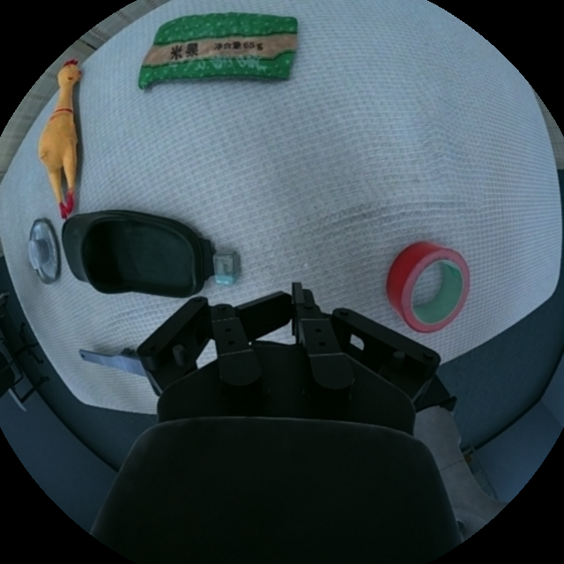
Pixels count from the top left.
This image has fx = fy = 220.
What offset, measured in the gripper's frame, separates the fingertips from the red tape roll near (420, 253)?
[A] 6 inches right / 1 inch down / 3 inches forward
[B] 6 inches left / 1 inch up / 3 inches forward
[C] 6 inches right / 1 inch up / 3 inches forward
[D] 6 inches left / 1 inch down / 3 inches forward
C
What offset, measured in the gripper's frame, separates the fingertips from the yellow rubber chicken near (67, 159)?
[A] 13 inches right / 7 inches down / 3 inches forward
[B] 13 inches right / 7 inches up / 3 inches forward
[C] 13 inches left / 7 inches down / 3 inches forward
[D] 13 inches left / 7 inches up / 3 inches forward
D
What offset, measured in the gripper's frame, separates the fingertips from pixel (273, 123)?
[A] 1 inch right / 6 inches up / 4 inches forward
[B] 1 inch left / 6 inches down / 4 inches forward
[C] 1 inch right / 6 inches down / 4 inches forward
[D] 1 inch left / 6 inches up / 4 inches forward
D
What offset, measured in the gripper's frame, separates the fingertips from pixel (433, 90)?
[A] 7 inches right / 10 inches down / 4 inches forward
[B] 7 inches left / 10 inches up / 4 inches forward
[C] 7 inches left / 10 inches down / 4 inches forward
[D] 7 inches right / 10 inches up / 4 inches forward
D
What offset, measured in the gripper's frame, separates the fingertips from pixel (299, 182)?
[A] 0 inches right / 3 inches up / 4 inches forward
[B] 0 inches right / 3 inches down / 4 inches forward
A
